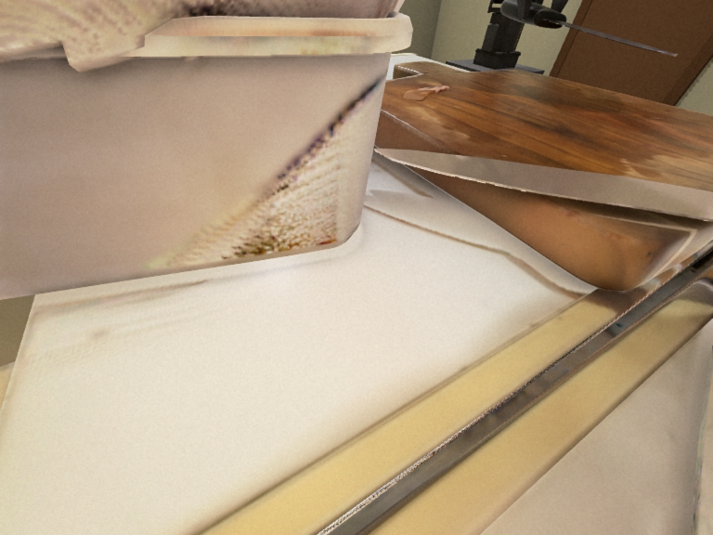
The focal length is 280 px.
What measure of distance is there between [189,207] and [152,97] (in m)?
0.040

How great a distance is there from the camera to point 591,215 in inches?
5.51

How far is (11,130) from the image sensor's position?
0.266 ft

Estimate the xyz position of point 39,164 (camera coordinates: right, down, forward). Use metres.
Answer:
(-0.102, -0.033, 0.089)

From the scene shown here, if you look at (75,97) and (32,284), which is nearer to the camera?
(75,97)

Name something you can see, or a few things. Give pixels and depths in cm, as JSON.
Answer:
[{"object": "white handled large knife", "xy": [694, 199], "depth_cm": 14.2}, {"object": "small plastic tub", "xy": [164, 197], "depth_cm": 10.7}, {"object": "black handled knife", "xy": [541, 19], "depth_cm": 30.0}]

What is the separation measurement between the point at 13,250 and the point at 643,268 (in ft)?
0.896

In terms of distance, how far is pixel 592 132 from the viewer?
225mm

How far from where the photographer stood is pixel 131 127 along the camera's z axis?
0.088m

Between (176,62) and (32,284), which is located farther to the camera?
(32,284)

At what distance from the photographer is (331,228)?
143 mm

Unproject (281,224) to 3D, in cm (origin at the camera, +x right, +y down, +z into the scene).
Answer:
(-3.5, -2.1, 13.1)

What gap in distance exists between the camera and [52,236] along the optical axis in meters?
0.107

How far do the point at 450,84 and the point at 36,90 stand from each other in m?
0.334

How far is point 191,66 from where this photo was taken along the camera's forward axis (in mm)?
81

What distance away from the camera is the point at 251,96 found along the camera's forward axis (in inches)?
3.57

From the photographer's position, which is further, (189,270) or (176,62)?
(189,270)

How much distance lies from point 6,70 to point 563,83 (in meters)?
0.483
